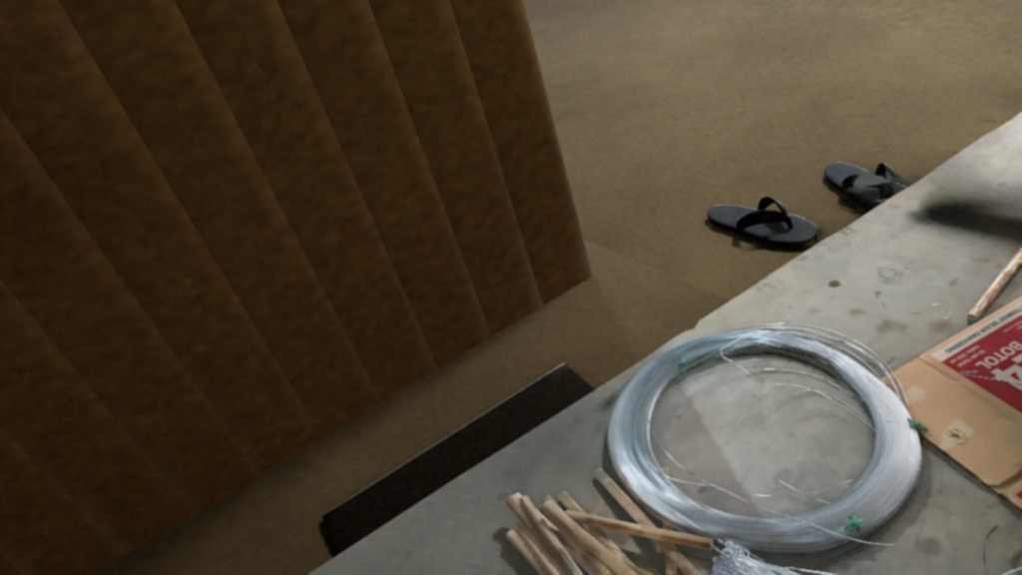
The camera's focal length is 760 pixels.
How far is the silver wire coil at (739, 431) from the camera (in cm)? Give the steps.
Real size ≈ 40.9 cm
Edges: (614, 407), (921, 468)
Size in the image = √((921 - 614)² + (468 - 407)²) = 313 px
Depth = focal length · real size / size in the image = 760 · 40.9 / 313 = 99.3 cm
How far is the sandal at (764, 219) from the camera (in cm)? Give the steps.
Real size ≈ 10.3 cm
Edges: (757, 241), (772, 198)
Size in the image = √((772 - 757)² + (241 - 198)²) = 46 px
Depth = focal length · real size / size in the image = 760 · 10.3 / 46 = 170.2 cm
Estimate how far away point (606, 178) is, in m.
2.105
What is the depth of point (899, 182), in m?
1.735
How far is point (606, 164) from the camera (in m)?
2.169
